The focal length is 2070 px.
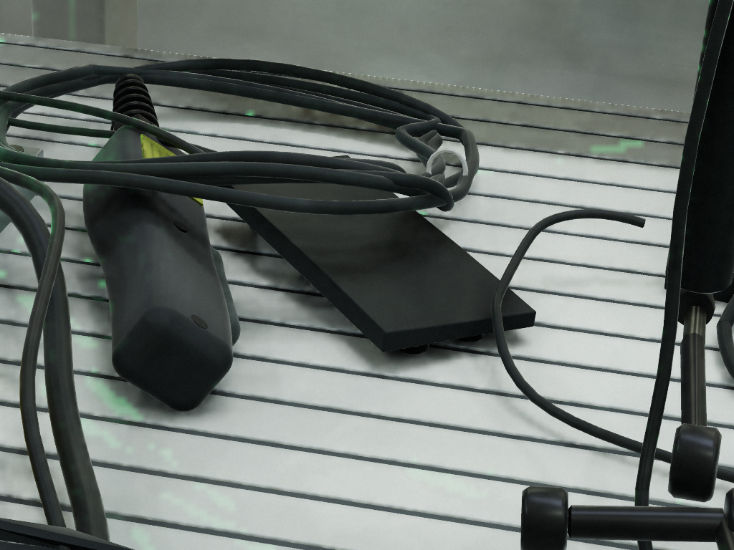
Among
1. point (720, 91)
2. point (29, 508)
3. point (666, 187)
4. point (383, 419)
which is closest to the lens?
point (720, 91)

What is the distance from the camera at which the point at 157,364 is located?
73.8cm

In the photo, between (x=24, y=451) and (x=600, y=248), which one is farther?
(x=600, y=248)

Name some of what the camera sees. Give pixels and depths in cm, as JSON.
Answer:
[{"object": "enabling switch", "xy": [168, 347], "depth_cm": 73.5}]

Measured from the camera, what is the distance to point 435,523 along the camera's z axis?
0.69 m

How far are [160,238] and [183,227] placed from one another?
0.03 m

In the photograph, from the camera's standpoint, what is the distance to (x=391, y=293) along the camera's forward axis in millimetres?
804

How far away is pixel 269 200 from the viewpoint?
2.589 feet

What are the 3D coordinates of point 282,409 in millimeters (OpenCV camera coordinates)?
(-31, 49, 756)

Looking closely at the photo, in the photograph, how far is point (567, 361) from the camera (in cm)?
79.8

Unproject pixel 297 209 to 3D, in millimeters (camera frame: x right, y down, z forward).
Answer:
(-26, -25, 791)

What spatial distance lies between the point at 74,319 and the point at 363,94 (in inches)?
9.35

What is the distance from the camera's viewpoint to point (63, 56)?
1.08 metres

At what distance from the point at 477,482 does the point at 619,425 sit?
0.07 metres

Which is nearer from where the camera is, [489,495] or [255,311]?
[489,495]

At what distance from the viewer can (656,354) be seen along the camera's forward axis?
0.81 metres

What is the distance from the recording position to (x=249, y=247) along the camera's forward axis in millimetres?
880

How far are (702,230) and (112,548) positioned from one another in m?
0.21
